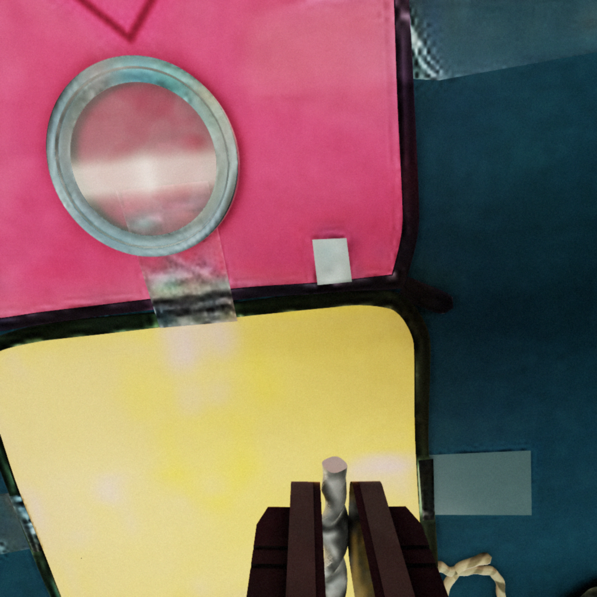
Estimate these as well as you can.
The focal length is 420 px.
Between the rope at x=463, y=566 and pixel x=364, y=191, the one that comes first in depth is pixel x=364, y=191.
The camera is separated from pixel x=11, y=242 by 0.25 metres.
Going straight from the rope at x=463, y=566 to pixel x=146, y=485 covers 0.24 metres.
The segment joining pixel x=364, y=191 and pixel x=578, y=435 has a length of 0.22 metres.
